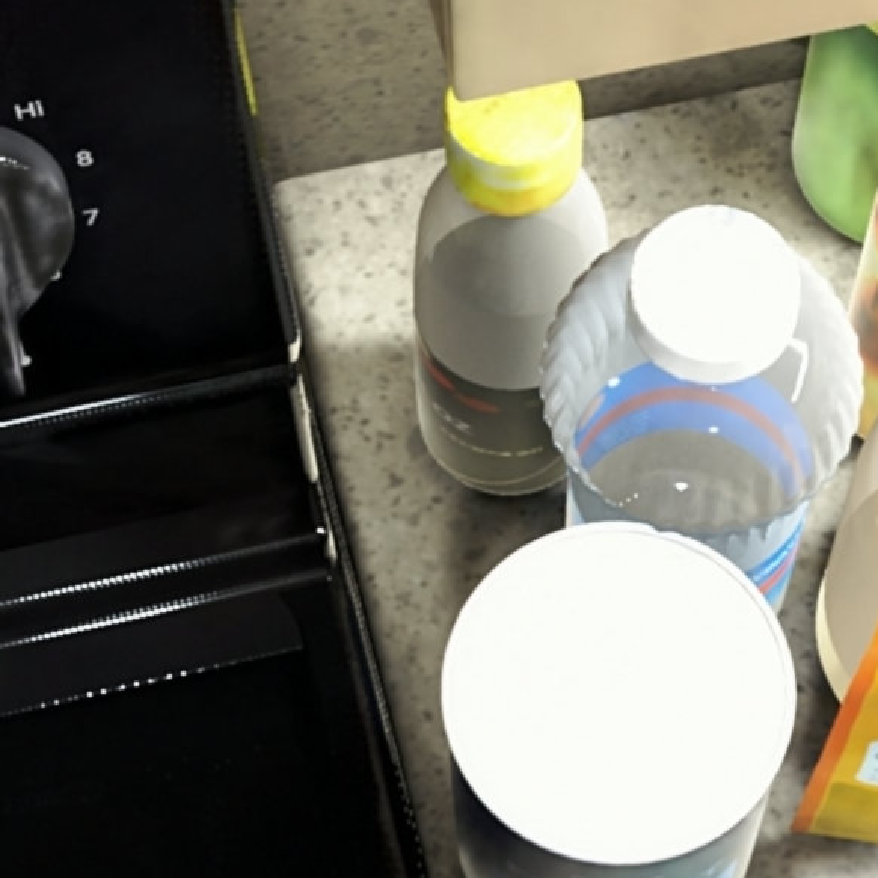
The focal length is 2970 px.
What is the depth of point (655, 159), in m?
0.95
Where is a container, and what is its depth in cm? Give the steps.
Position in the image: (554, 685)
Endpoints: (440, 691), (767, 797)
Apparent span = sqrt((767 - 440)^2 + (797 - 691)^2) = 344 px
Real span ≈ 8.7 cm
Distance = focal length * real span / apparent span = 2970 * 8.7 / 344 = 75.1 cm
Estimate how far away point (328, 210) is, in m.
0.93
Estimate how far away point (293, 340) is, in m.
0.70
